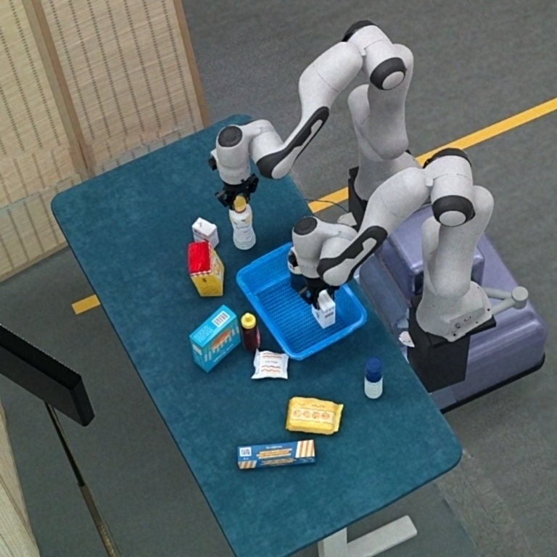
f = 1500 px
How far back from the lens is the long blue box at pixel (x=245, y=460) in centimetres? Answer in JSON.
=> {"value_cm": 422}
Is the white juice bottle at pixel (x=242, y=221) more distant from the camera than 200 cm? Answer in JSON.
=> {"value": true}
What's the distance from my viewpoint to the blue basket at pixel (x=249, y=288) in centimetres? Answer in JSON.
=> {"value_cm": 450}
What distance is the spot at (x=497, y=355) from the camera at in centimetres? Answer in JSON.
=> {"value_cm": 480}
Let me know the depth of the light blue cereal box at pixel (x=206, y=355). Measure in centimetres. Answer in JSON.
=> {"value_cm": 433}
